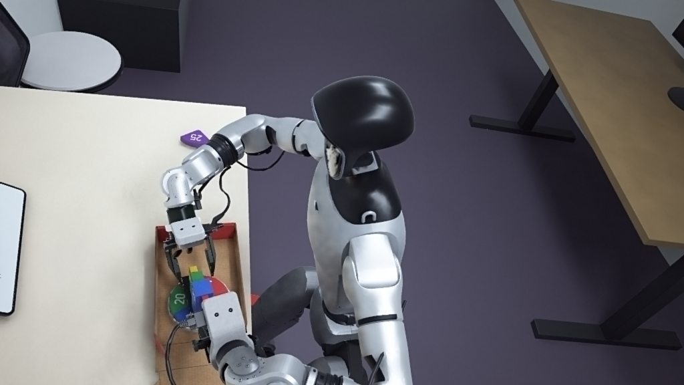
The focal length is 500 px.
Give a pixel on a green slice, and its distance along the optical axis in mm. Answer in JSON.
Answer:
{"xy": [176, 297], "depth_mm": 935}

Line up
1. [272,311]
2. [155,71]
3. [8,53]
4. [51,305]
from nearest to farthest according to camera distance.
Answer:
[51,305], [272,311], [8,53], [155,71]

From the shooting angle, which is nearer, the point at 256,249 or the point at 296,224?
the point at 256,249

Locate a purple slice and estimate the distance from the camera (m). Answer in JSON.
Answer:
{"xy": [198, 136], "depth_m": 1.241}

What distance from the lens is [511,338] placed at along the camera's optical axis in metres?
1.96

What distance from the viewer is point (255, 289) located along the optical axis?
1874mm

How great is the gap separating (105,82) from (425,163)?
1.51m

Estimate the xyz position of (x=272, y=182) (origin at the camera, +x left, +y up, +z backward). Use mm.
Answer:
(311, 47, -2258)

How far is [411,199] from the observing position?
2.37 m

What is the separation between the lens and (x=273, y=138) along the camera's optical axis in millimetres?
975

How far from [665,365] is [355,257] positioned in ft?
6.35

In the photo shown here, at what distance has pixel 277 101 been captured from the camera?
104.65 inches

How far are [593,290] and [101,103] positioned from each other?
2.07 m

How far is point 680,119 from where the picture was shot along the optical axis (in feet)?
6.29

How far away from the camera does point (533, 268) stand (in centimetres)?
223.4

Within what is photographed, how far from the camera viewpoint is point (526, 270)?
2217mm

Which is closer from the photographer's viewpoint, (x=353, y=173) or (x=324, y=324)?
(x=353, y=173)

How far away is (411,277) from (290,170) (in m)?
0.74

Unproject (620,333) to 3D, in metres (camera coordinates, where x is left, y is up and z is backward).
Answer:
(-1.097, -0.557, -1.978)
